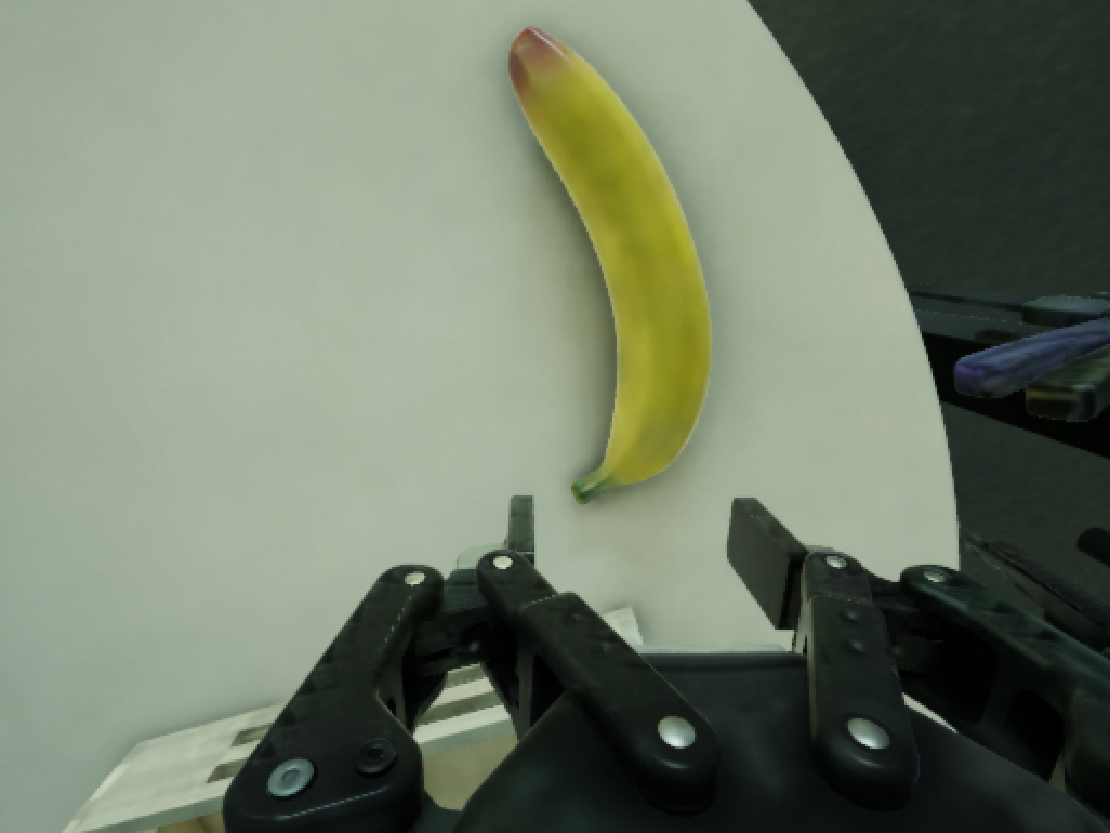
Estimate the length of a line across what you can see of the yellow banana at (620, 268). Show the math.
Actual size ≈ 15.0 cm
Opposite edges: (590, 65), (652, 475)
Size in the image = √((652 - 590)² + (475 - 65)²) = 415 px
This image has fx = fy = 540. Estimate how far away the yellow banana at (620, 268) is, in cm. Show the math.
Depth = focal length × actual size / size in the image = 540 × 15.0 / 415 = 19.5 cm
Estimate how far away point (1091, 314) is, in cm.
29.2
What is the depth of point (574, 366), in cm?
24.2
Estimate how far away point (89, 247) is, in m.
0.225
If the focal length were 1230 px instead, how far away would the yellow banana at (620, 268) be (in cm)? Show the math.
Depth = focal length × actual size / size in the image = 1230 × 15.0 / 415 = 44.5 cm
